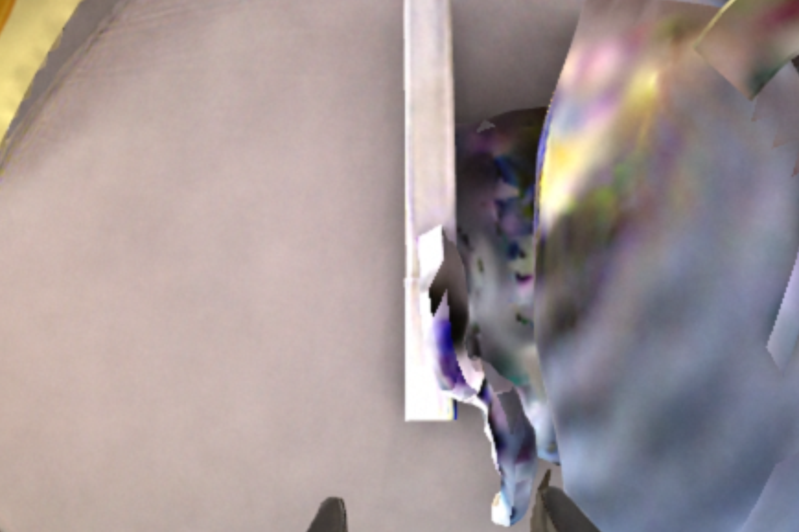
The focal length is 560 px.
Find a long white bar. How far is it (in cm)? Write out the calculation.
Location: (433, 131)
Edge pixels: (405, 195), (454, 195)
Size in pixels = 454 - 405 = 49 px
True size: about 1.6 cm
Depth = focal length * true size / size in pixels = 560 * 1.6 / 49 = 18.3 cm
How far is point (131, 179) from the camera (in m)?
0.20
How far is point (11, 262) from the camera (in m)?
0.20
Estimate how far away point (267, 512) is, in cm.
20.1
